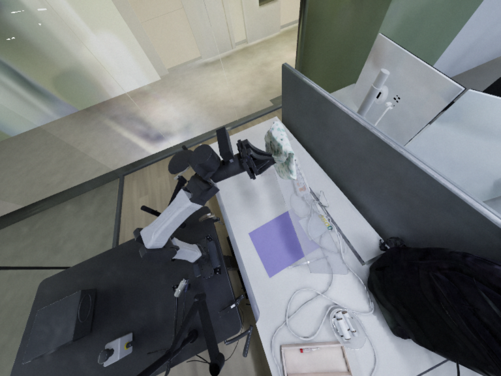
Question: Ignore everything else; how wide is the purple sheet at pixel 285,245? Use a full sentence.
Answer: The true width of the purple sheet at pixel 285,245 is 24.5 cm.

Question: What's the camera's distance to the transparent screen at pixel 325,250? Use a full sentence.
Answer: The distance from the camera to the transparent screen at pixel 325,250 is 51.9 cm.

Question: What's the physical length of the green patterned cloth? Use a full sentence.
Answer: The physical length of the green patterned cloth comes to roughly 17.0 cm.

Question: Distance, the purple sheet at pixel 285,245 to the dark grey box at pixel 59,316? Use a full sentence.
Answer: The distance separating the purple sheet at pixel 285,245 and the dark grey box at pixel 59,316 is roughly 121.5 cm.

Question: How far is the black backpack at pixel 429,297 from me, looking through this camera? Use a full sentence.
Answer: The camera sees the black backpack at pixel 429,297 at a depth of 46.6 cm.

